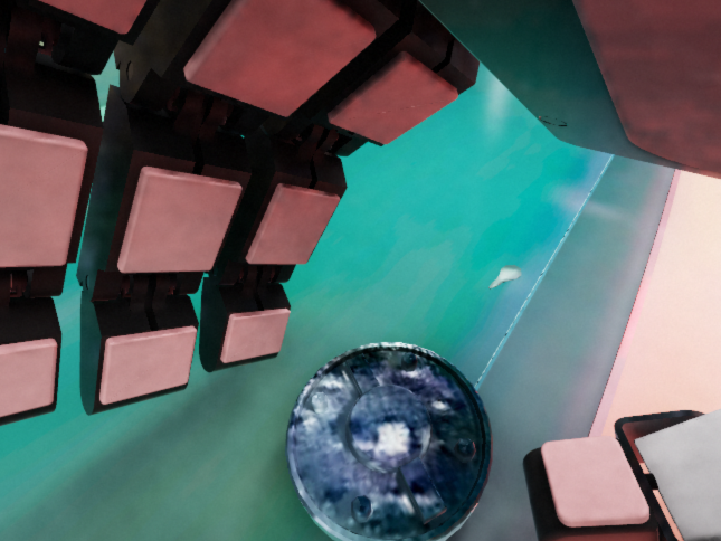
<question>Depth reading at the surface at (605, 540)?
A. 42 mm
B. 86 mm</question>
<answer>B. 86 mm</answer>
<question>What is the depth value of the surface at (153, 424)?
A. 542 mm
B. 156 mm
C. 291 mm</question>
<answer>B. 156 mm</answer>
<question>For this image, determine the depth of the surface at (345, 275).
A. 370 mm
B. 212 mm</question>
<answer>B. 212 mm</answer>
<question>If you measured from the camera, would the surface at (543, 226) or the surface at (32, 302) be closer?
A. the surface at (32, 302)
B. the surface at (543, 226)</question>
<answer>A. the surface at (32, 302)</answer>
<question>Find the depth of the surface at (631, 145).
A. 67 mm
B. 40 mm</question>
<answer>A. 67 mm</answer>
